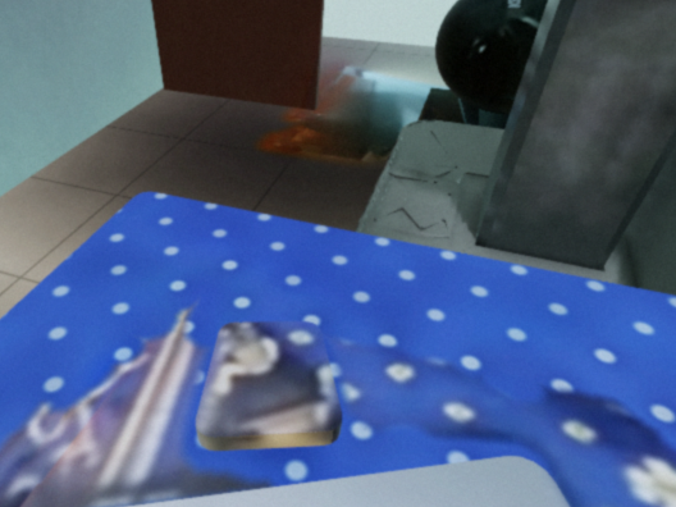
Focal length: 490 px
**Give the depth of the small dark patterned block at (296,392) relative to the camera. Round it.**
16 cm

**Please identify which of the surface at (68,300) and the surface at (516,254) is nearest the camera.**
the surface at (68,300)

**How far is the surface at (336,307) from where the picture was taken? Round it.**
20 cm

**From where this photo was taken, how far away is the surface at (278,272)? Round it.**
22 cm

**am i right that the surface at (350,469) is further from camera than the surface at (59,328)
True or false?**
false

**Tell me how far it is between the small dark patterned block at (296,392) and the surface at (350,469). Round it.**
3 cm

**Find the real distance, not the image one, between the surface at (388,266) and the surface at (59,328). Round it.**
14 cm

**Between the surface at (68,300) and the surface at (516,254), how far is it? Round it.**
46 cm

